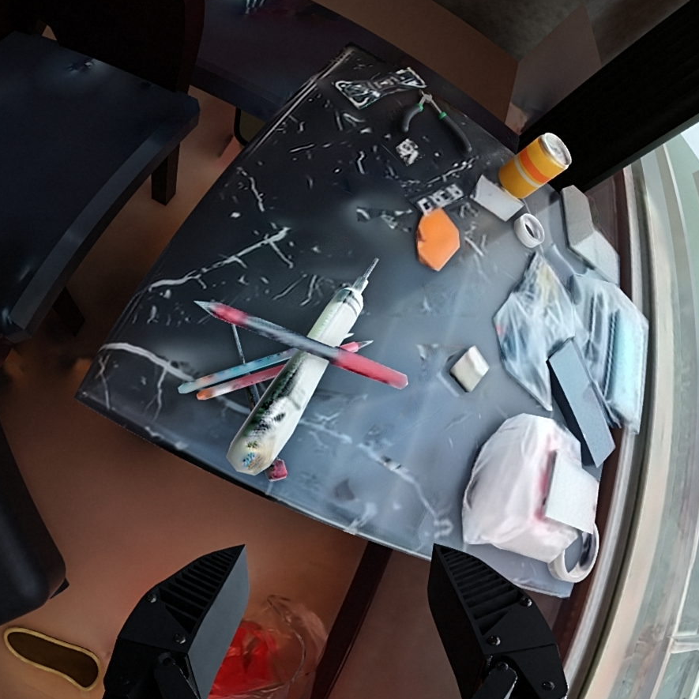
Prompt: how far past the white plastic package located at <505, 518> is the crumpled clear plastic bag located at <543, 317>, depth-wise
No need to be exact. Write numbers in words.
Response: Twelve centimetres.

Prompt: Depth estimate for the spot at <226, 661>, please. No need to be exact. Write numbers in words.
Response: Sixty-three centimetres.

Prompt: How far does the camera sit from the dark brown slipper located at <64, 655>? No need to be exact. Write numbers in words.
Response: Fifty-seven centimetres.

Prompt: Say the depth of the spot at <142, 4>. No need to be exact. Write numbers in words.
Response: Forty-two centimetres.

Prompt: Of the two, the spot at <206, 582> and the spot at <618, 43>, which one is farther back?
Response: The spot at <618, 43>.

Prompt: How far from the camera would you say the electric screwdriver located at <292, 395> is? No need to be exact. Write numbers in words.
Response: Twenty-eight centimetres.

